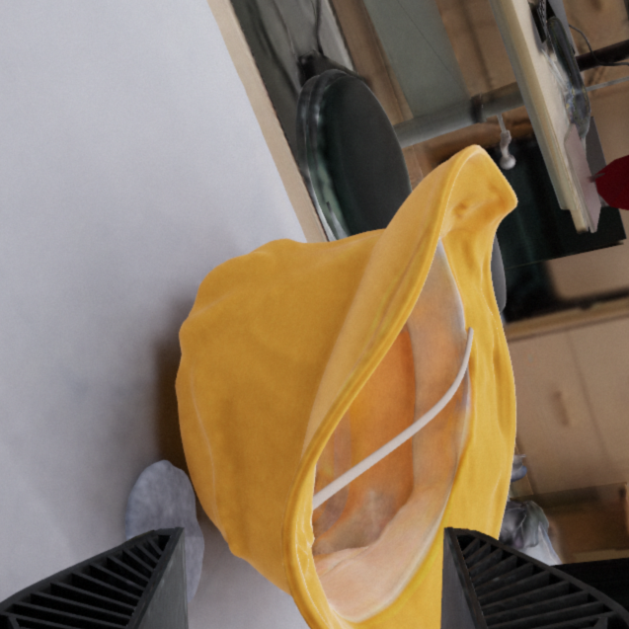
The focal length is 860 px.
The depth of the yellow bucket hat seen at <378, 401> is 39.7 centimetres.
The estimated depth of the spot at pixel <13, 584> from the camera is 22.6 centimetres.
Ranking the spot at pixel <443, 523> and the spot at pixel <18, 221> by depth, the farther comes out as the spot at pixel <443, 523>.
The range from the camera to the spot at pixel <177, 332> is 31.8 centimetres.
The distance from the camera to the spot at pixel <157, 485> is 28.2 centimetres.
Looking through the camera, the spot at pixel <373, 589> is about 29.8 centimetres away.
